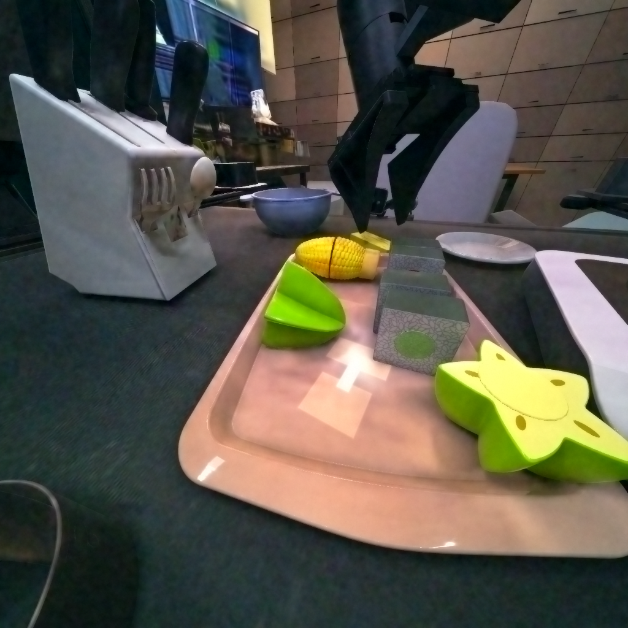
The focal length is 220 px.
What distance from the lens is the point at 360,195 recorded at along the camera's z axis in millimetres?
240

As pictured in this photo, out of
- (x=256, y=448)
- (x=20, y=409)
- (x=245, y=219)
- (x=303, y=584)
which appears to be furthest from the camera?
(x=245, y=219)

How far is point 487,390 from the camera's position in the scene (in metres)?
0.074

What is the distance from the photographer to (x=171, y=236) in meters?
0.192

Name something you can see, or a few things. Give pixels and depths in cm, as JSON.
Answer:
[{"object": "green toy star fruit", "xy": [293, 299], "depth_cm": 12.3}, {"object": "grey-green block", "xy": [437, 245], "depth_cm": 16.8}, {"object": "toy kitchen knife", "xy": [111, 46], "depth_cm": 12.1}]

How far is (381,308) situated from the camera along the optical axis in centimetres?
13.1

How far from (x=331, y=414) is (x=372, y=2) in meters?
0.323

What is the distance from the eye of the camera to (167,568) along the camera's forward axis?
6.5 centimetres

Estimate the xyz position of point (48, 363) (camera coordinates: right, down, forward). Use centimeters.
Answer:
(-16.2, 3.0, 13.3)

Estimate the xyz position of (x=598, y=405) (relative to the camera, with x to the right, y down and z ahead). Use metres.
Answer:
(0.097, 0.031, 0.074)

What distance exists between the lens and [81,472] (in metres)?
0.085

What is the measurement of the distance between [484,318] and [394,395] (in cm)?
8.3

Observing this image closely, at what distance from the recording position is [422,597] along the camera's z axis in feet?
0.195

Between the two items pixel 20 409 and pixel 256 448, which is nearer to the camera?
pixel 256 448

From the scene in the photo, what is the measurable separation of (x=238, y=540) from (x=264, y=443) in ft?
0.092

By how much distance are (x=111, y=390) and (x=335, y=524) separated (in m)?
0.127

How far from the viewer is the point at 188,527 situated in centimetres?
7.2

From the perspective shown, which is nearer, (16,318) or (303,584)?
(303,584)
